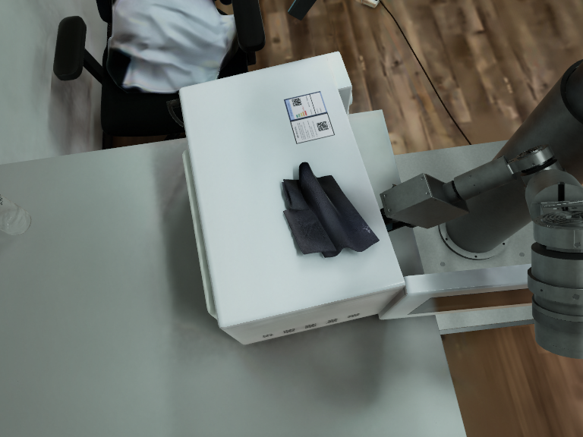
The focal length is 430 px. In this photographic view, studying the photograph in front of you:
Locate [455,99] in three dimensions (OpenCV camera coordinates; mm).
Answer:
(715, -522, 1931)

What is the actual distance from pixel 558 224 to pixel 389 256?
0.24 meters

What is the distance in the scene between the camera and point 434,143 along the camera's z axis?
185.3cm

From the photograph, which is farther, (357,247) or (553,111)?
(553,111)

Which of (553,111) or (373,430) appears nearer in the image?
(553,111)

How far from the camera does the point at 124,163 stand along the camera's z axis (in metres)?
1.01

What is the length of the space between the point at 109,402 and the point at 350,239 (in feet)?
1.90

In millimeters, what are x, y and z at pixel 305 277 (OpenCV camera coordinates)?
(19, 86, 627)

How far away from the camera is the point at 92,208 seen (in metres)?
0.96

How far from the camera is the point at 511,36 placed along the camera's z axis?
204.8 cm

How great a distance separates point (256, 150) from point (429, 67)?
1.57 metres

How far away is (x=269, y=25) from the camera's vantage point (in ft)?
6.99

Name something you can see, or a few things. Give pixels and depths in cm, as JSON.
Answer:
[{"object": "dark blue cloth", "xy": [316, 227], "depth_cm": 63.9}, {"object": "clear water bottle", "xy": [16, 220], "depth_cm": 90.2}, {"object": "white microwave", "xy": [304, 108], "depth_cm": 73.5}]

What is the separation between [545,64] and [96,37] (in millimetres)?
2025

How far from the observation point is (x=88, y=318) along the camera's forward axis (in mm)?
872

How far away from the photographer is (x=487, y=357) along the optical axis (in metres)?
1.53

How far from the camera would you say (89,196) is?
97.6 centimetres

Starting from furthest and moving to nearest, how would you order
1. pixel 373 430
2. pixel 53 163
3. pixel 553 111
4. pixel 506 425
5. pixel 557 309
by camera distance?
pixel 506 425 → pixel 53 163 → pixel 373 430 → pixel 553 111 → pixel 557 309
